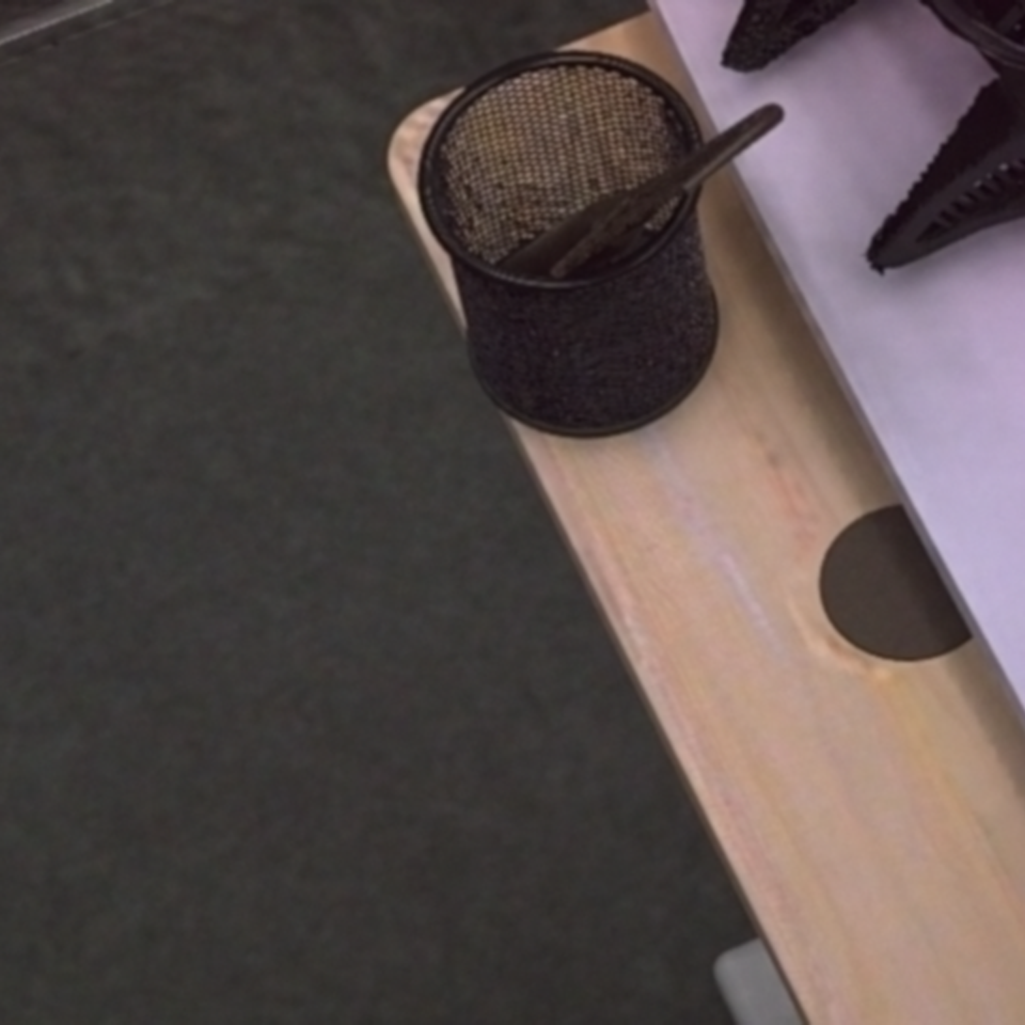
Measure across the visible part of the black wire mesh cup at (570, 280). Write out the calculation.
Actual span ≈ 12.9 cm
Edges: (550, 51), (584, 439)
Apparent span = √((584 − 550)² + (439 − 51)²) = 389 px
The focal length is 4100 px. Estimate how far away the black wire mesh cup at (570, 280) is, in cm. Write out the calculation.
Depth = focal length × actual span ÷ apparent span = 4100 × 12.9 ÷ 389 = 136.0 cm
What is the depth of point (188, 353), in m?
2.123
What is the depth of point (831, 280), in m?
1.337
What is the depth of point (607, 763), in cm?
197.0
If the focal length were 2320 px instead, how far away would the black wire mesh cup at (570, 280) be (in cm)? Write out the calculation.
Depth = focal length × actual span ÷ apparent span = 2320 × 12.9 ÷ 389 = 76.9 cm
